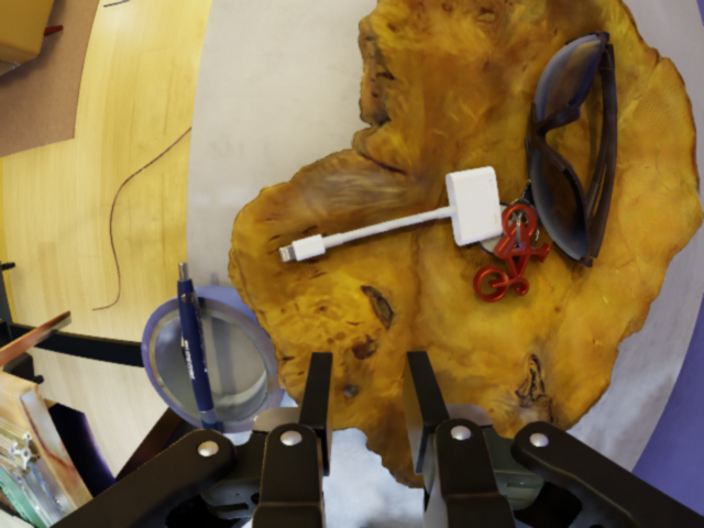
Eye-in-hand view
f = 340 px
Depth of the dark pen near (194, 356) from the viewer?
16.8 centimeters.
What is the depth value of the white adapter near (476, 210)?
16.3 centimeters.
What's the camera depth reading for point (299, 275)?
15.6 centimeters.
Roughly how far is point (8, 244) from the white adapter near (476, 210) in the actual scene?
177.4 centimeters.
